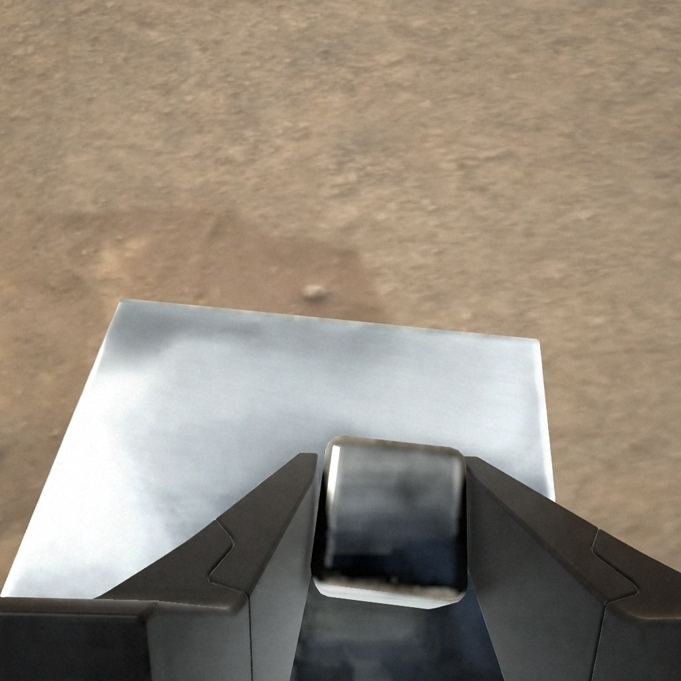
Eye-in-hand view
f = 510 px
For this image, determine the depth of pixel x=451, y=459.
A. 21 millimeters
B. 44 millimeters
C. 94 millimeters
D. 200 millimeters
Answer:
C
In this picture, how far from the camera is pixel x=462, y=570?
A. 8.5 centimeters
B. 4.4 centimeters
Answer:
A
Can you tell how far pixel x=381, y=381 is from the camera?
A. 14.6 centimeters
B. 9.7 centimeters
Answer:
A
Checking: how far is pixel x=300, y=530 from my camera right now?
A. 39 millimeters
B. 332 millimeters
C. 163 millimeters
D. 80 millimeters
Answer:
D
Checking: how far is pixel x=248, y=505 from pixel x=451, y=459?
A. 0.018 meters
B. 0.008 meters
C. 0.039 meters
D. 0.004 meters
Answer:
C
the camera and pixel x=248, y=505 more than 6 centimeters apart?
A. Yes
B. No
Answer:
A
